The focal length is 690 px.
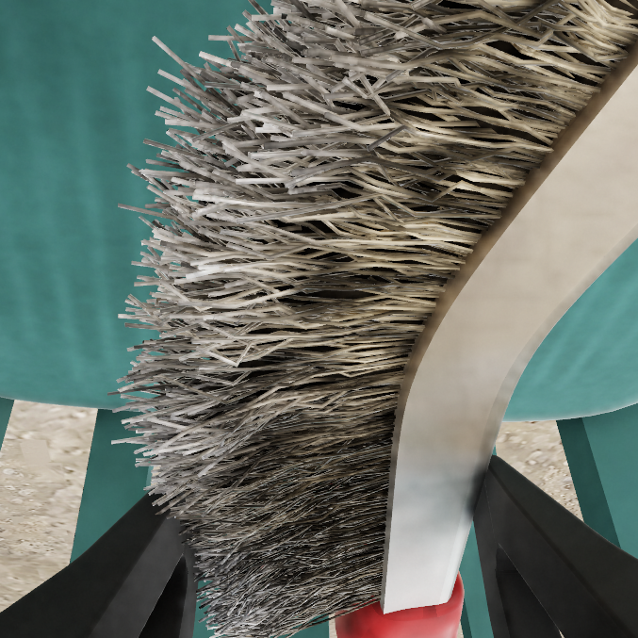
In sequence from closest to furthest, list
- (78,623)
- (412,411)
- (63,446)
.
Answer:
(78,623), (412,411), (63,446)

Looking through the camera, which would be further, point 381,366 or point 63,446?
point 63,446

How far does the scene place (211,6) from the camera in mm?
153

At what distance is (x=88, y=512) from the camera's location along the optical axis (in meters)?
0.268

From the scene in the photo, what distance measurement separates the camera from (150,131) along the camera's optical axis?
176 mm

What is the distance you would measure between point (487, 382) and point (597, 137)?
0.036 meters

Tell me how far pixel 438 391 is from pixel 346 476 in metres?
0.024

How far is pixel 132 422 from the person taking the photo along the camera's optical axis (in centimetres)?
8.4

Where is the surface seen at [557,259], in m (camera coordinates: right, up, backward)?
(0.025, 0.006, -0.072)

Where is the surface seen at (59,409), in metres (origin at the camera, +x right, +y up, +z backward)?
(-0.363, -0.127, -0.967)

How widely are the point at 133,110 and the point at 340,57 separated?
0.141 m

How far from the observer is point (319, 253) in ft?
0.220

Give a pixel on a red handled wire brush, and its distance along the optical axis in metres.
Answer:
(445, 151), 0.059 metres

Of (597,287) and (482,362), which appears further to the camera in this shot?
(597,287)

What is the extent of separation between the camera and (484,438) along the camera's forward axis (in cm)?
9.8

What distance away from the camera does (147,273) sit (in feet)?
0.706

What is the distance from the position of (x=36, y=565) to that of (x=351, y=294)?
1.498 meters

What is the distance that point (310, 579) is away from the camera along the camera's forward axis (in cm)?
12.5
